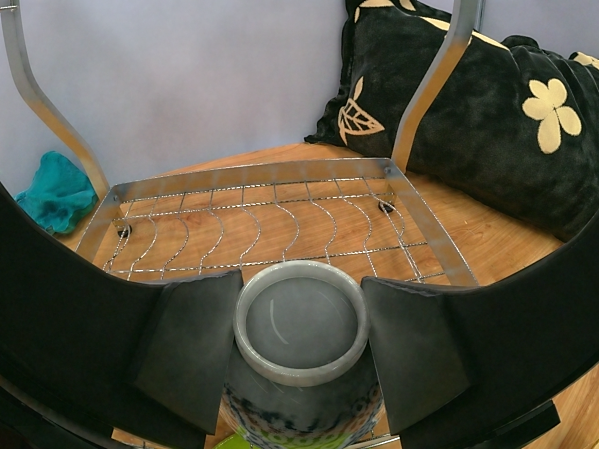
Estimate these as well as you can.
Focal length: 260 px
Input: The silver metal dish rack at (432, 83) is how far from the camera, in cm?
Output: ~19.8 centimeters
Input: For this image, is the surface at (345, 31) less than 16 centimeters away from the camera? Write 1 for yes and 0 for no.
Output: 0
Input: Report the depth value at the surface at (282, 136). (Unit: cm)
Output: ~51.1 centimeters
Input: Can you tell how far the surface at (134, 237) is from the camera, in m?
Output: ~0.311 meters
